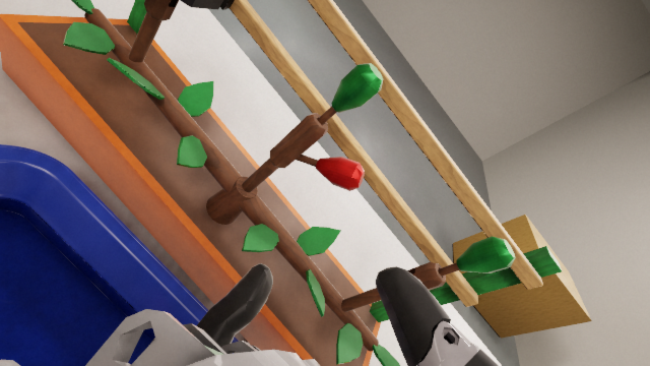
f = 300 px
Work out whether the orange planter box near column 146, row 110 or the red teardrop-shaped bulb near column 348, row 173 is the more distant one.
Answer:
The orange planter box is farther.
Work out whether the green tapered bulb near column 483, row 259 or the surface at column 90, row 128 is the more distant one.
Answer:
The surface at column 90, row 128 is farther.
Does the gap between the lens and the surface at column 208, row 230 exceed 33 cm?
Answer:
No.
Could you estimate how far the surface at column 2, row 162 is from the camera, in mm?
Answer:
It's about 153 mm away.
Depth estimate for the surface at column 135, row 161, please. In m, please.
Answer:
I'd estimate 0.185 m.
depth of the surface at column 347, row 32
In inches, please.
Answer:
About 6.6 in.
